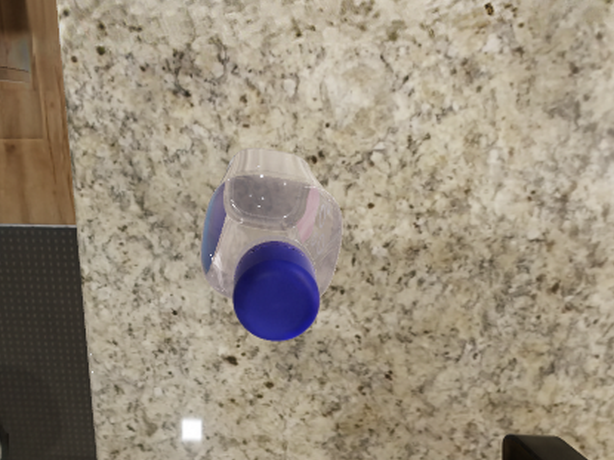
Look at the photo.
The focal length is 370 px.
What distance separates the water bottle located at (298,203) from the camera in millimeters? I'd say 158 mm.
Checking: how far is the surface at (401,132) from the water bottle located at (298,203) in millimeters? roughly 166 mm
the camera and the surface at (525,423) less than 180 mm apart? no
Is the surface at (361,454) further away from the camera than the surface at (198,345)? yes
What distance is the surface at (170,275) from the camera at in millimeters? The depth is 306 mm.
